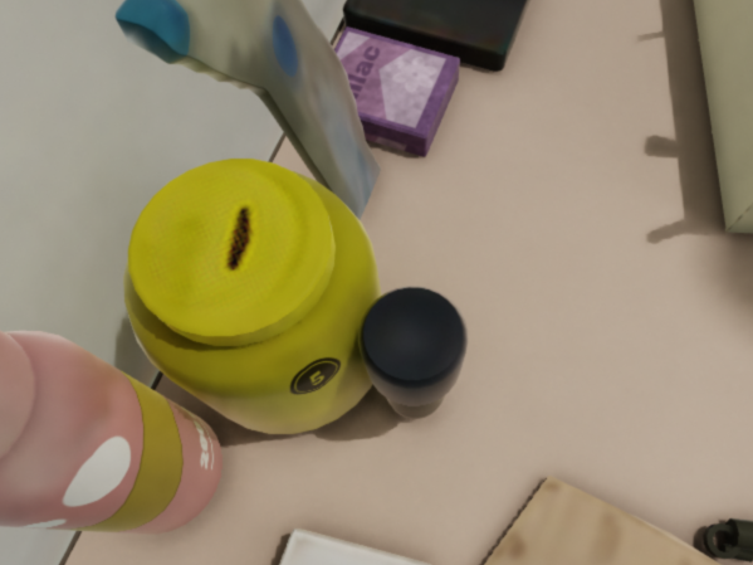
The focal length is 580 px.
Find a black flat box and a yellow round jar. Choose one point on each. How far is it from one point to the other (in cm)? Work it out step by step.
Black flat box: pixel (469, 15), depth ≈ 37.5 cm
Yellow round jar: pixel (284, 355), depth ≈ 21.3 cm
Difference across the image ≈ 22.7 cm
Depth difference = 37.5 − 21.3 = 16.2 cm
Total distance = √(difference across the image² + depth difference²) = √(22.7² + 16.2²) = 27.9 cm
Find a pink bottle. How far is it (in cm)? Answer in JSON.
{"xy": [87, 424], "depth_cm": 17.3}
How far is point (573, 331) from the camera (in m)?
0.317
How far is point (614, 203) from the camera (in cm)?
34.6
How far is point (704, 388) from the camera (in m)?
0.307
